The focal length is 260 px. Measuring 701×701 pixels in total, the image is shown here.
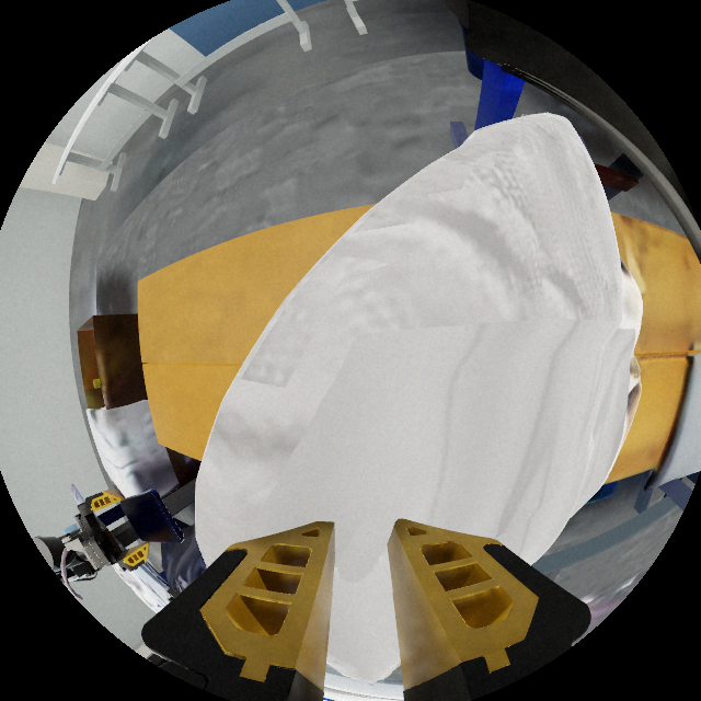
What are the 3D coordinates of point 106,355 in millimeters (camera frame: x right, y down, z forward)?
(-801, 16, 567)

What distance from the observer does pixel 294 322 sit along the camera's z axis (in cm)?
5.8

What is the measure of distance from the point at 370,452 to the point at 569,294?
4.71 inches

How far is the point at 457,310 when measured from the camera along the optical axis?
0.214ft

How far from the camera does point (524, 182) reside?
69 mm

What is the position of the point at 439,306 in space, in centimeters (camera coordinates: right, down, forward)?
(2.3, -1.1, 6.2)

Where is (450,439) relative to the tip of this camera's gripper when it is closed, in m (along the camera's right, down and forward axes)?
(0.037, -0.026, 0.019)

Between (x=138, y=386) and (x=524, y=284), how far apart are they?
3.371 feet

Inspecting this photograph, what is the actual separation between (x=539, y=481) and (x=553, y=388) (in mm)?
82

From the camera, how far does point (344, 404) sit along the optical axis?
0.06 meters

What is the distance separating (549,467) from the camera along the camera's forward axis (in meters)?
0.14

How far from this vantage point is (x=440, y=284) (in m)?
0.06

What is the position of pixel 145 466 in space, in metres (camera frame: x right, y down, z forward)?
(-0.698, 0.393, 0.606)

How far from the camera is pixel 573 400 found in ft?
0.45

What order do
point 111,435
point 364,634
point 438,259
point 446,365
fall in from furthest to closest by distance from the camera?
point 111,435 → point 364,634 → point 446,365 → point 438,259

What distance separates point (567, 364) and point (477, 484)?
97 mm

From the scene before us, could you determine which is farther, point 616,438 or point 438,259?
point 616,438

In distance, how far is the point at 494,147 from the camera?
0.07m

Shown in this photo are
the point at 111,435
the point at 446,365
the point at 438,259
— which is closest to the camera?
the point at 438,259

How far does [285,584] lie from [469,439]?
0.305ft

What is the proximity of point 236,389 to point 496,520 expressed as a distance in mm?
199

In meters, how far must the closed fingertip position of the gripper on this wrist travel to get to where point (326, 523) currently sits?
0.01

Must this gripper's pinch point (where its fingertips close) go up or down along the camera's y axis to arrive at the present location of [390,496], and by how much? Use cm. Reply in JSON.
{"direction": "up", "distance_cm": 1.8}

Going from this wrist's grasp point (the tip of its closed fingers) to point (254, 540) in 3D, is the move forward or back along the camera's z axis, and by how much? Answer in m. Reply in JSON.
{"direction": "back", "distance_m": 0.021}

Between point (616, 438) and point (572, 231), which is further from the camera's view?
point (616, 438)

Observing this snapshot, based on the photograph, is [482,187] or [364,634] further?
[364,634]

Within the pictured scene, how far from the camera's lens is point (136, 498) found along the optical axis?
0.767ft
